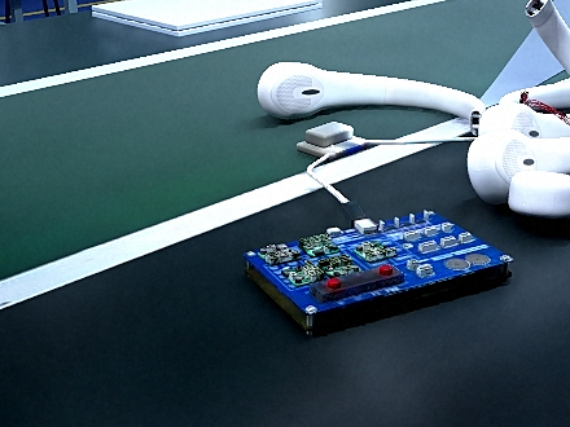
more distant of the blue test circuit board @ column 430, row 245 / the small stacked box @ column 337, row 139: The small stacked box.
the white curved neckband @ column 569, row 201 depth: 27.3 inches.
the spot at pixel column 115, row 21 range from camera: 59.9 inches.
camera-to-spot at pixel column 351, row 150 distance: 35.3 inches.
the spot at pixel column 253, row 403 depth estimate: 20.3 inches.
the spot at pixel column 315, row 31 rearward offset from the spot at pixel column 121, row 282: 30.8 inches.
